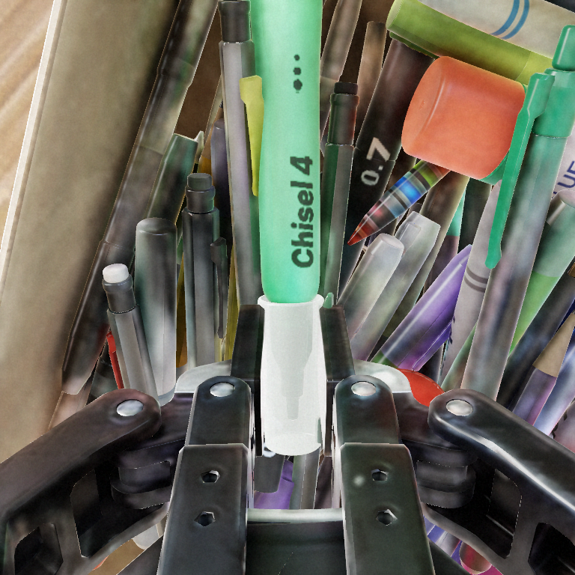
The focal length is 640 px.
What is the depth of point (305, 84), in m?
0.16
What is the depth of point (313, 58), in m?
0.16
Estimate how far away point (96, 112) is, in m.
0.15
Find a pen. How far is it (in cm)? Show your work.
Pixel: (549, 100)
Edges: (497, 202), (546, 216)
Span in pixels = √((546 - 497)² + (216 - 202)²) = 51 px
Physical span ≈ 1.2 cm
Depth = focal length × physical span / span in pixels = 640 × 1.2 / 51 = 15.1 cm
